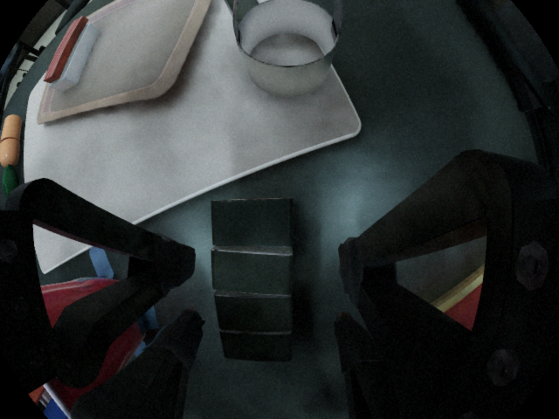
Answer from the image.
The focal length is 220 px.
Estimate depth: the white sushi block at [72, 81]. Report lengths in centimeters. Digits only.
11.1

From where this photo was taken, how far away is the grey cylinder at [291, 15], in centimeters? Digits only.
9.6

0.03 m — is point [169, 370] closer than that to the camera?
No.

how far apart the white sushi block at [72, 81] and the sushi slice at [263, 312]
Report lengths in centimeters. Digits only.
25.9

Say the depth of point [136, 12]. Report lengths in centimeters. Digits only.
11.3

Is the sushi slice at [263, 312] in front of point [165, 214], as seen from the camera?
Yes.

